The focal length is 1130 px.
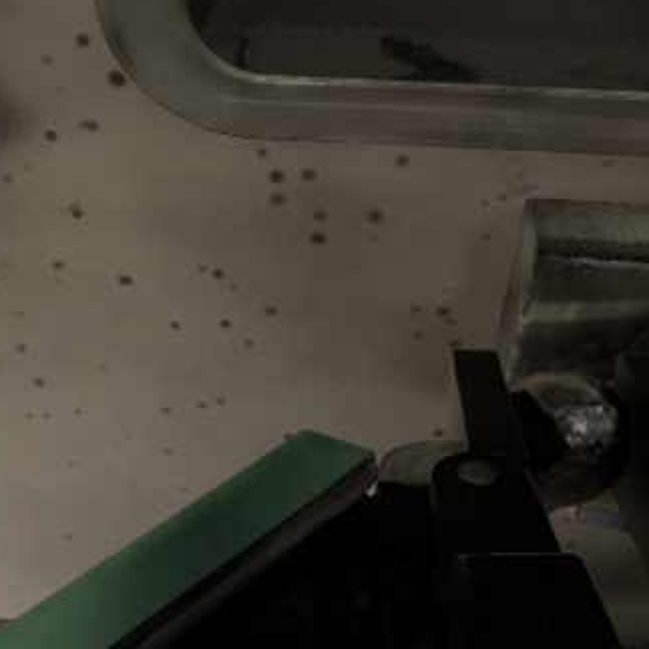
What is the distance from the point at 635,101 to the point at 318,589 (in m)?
0.12

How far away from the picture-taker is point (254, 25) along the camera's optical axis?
21.1 cm

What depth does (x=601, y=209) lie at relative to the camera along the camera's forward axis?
219 mm

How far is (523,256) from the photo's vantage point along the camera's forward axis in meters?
0.22

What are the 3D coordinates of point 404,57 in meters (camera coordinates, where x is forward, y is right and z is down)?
(0.207, 0.015, -0.049)

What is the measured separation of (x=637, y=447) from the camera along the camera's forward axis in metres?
0.16

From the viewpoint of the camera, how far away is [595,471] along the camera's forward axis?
0.489 ft

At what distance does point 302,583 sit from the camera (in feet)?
0.36

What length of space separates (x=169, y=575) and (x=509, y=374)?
0.465 ft

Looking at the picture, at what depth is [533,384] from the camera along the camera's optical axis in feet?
0.52

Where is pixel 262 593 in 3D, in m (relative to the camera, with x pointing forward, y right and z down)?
(0.108, -0.006, 0.026)

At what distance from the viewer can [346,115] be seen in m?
0.21

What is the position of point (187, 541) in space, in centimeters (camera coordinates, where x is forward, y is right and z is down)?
(10.4, -1.3, 2.0)

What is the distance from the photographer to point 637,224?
8.54 inches
